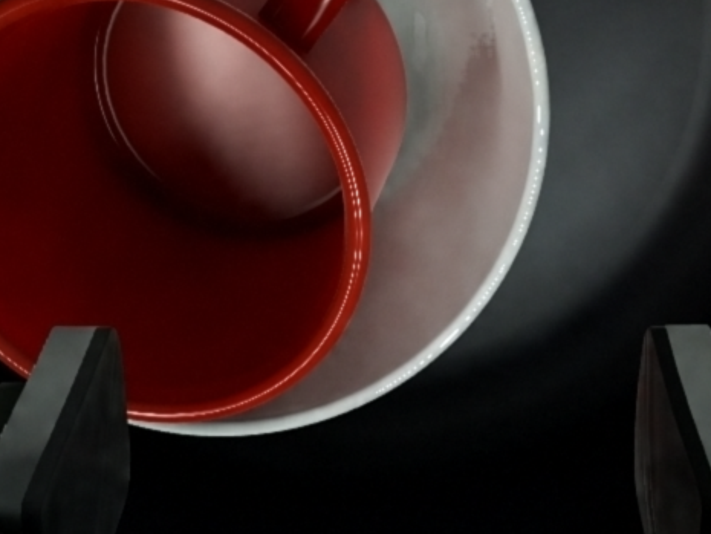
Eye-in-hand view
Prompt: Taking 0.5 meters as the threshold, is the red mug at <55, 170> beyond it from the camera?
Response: No.

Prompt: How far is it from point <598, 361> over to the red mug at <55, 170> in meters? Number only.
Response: 0.148

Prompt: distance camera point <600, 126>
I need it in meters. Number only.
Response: 0.370

